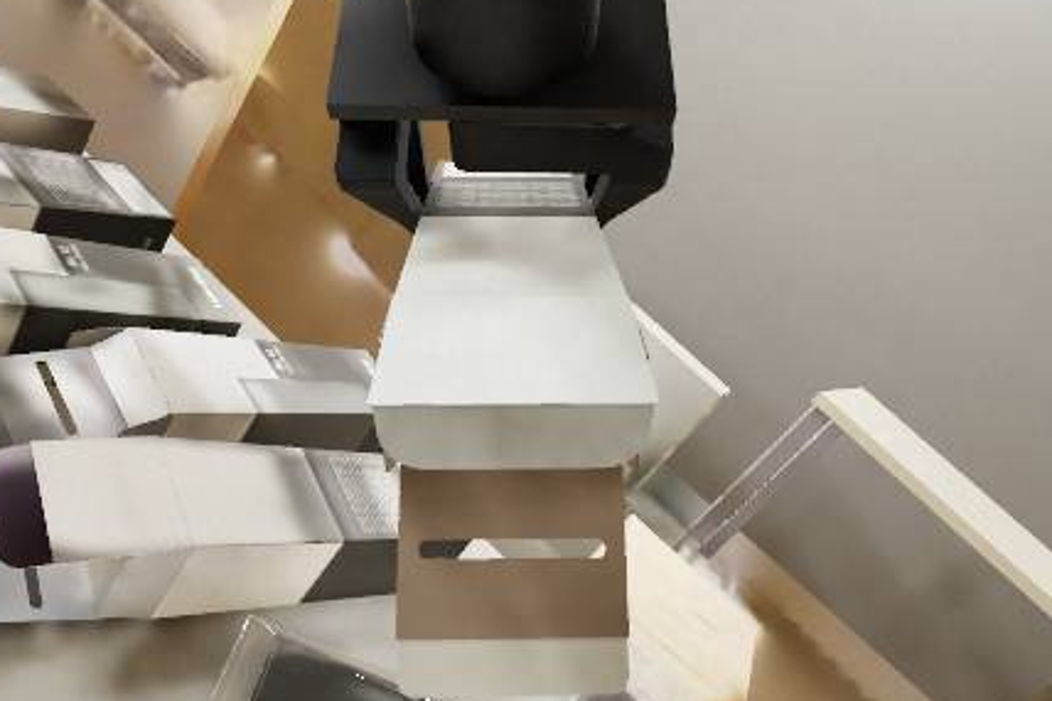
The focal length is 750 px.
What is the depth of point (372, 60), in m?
0.225
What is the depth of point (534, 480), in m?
0.204
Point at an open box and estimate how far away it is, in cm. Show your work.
Location: (195, 534)
Edge pixels: (157, 435), (161, 616)
Size in the image = √((161 - 157)² + (616 - 435)²) = 181 px
Real size ≈ 7.9 cm
Depth = focal length · real size / size in the image = 750 · 7.9 / 181 = 32.7 cm
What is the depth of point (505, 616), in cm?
19.6
